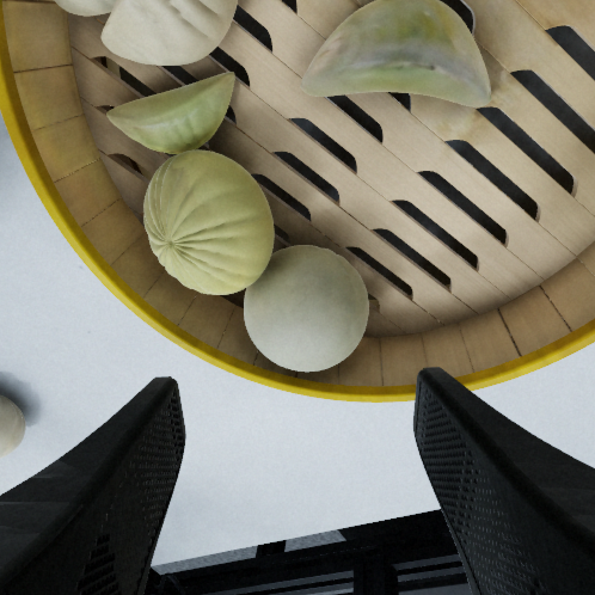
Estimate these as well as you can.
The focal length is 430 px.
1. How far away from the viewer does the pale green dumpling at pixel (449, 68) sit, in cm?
12.0
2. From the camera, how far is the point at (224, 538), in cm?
36.6
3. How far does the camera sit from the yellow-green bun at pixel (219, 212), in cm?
14.0
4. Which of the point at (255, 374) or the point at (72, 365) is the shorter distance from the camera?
point at (255, 374)
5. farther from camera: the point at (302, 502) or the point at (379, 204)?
point at (302, 502)
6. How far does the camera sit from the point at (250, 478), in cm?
31.8
